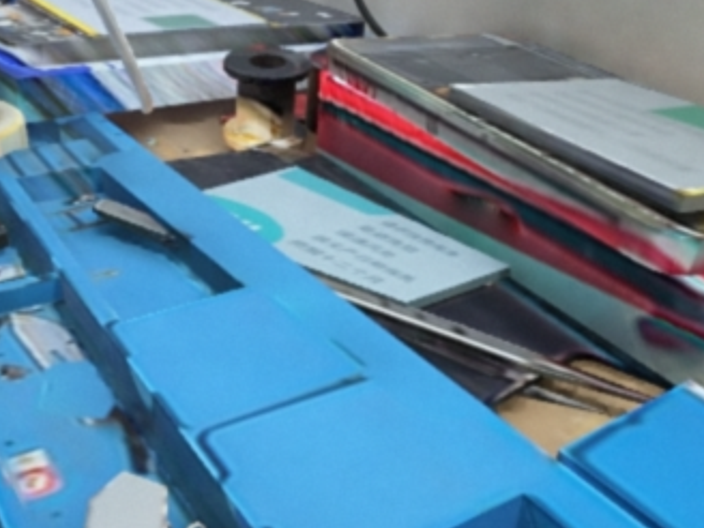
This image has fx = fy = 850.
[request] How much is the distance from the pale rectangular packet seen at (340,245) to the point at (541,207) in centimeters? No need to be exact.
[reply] 5 cm
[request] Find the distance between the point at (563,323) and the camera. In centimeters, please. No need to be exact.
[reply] 21 cm
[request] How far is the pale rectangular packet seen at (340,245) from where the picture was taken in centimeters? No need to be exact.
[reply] 24 cm
